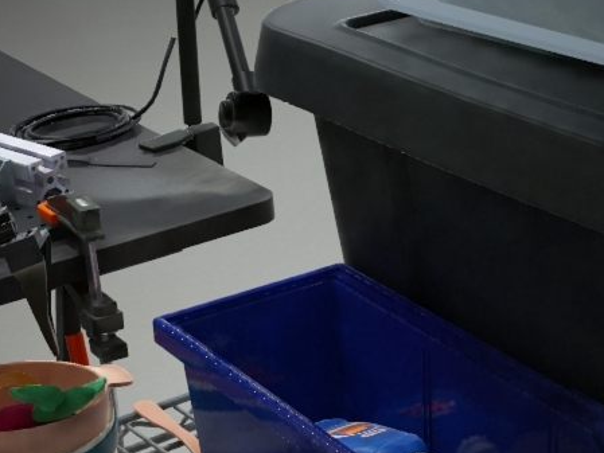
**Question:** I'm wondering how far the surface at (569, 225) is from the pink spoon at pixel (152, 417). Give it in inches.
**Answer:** 16.9 inches

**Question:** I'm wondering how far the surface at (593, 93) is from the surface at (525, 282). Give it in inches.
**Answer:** 4.7 inches

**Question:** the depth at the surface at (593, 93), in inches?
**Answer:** 40.4 inches

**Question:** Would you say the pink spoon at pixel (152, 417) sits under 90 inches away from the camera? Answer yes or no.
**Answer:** Yes

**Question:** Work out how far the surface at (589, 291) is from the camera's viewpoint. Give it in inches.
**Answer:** 40.5 inches

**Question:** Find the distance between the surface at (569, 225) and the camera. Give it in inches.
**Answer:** 40.3 inches

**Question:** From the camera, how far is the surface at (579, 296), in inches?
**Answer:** 40.9 inches

